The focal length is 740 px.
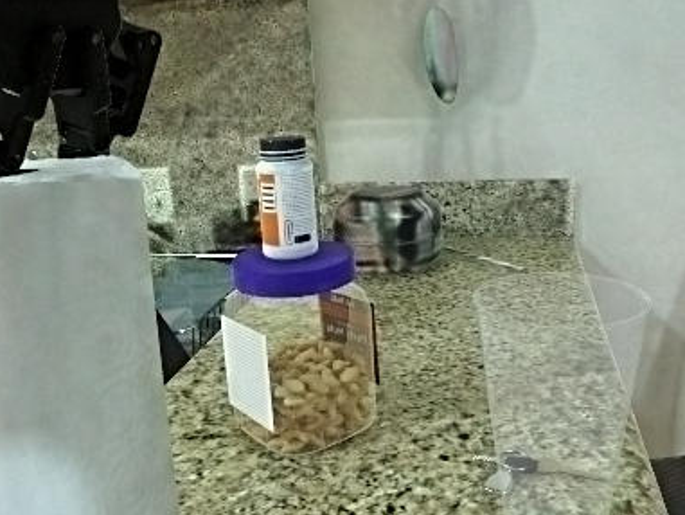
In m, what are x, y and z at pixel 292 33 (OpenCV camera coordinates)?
(-0.094, -0.409, 1.344)

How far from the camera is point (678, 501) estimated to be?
1.112m

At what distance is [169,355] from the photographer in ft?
3.361

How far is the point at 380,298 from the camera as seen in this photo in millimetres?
1077

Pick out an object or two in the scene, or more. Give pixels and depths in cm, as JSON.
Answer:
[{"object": "dark round appliance", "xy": [416, 242], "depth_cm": 116.2}, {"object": "clear container", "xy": [561, 370], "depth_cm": 44.4}]

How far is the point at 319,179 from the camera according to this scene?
4.623 ft

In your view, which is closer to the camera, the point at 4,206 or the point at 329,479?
the point at 4,206

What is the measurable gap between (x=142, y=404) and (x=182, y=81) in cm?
116.0

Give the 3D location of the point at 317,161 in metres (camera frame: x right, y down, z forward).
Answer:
(-0.049, -0.183, 1.399)

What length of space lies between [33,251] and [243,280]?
348mm

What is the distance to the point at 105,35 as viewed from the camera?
0.364m

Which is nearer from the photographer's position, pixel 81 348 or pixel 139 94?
pixel 81 348

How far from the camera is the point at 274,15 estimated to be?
4.404ft

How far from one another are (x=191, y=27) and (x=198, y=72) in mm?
83

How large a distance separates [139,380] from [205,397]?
0.462 m

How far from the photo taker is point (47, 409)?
30.4 centimetres

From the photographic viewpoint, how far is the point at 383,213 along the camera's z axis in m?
1.151
